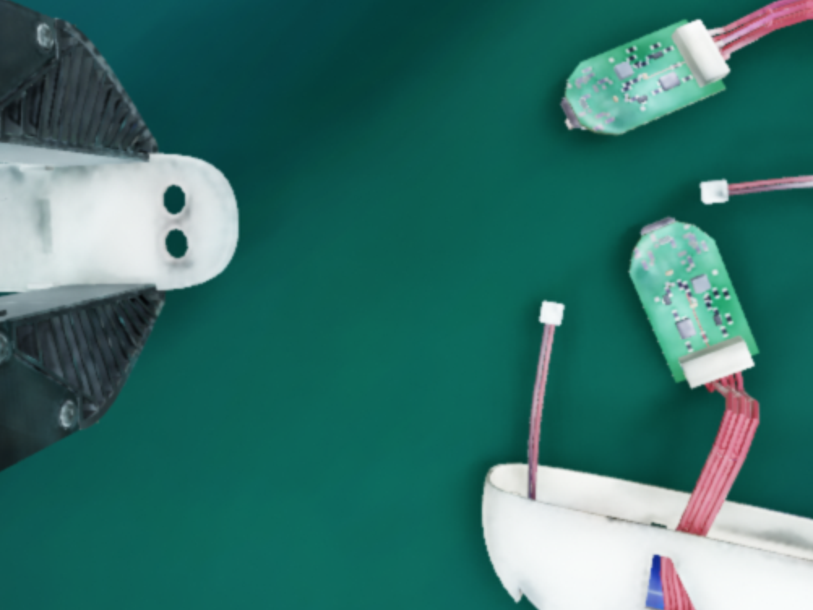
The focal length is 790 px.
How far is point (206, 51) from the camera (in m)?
0.26
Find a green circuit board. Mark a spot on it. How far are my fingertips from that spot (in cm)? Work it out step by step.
Where the fingertips would meet: at (115, 224), depth ≈ 19.1 cm
Green circuit board: at (682, 266), depth ≈ 20.0 cm
Ahead = object depth - fingertip depth = 20.0 - 19.1 = 0.9 cm
Right of the fingertips ≈ 14.0 cm
Down from the fingertips ≈ 1.0 cm
Straight-line distance = √(ahead² + right² + down²) = √(0.9² + 14.0² + 1.0²) = 14.1 cm
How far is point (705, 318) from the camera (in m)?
0.20
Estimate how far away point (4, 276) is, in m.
0.20
